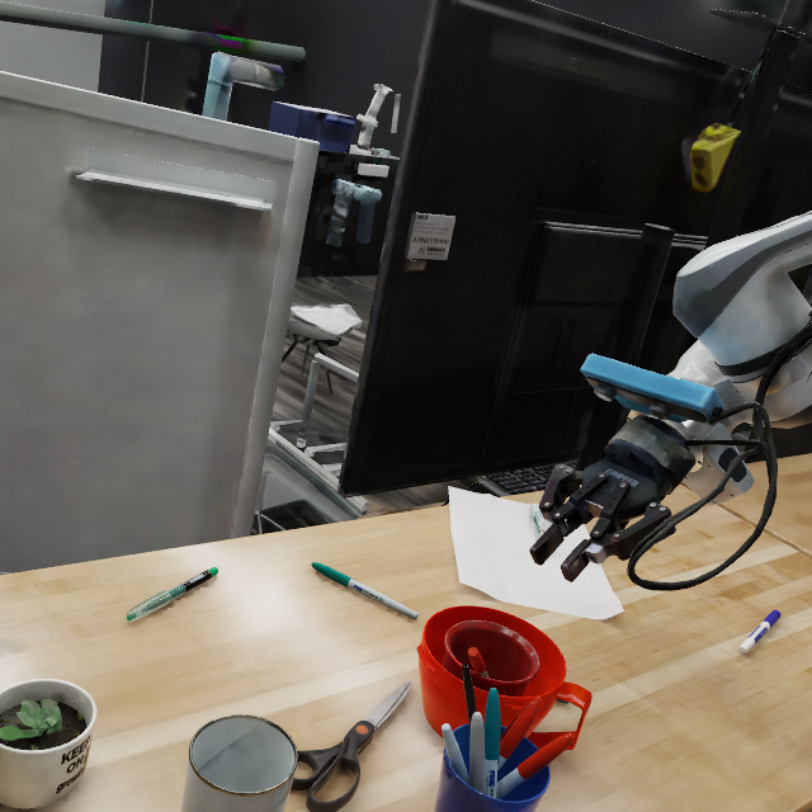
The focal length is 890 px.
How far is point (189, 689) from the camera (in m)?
0.801
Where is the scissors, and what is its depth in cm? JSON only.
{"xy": [322, 765], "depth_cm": 73.4}
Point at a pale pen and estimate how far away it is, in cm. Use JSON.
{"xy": [357, 586], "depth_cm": 100.5}
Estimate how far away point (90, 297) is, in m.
1.851
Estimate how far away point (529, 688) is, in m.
0.867
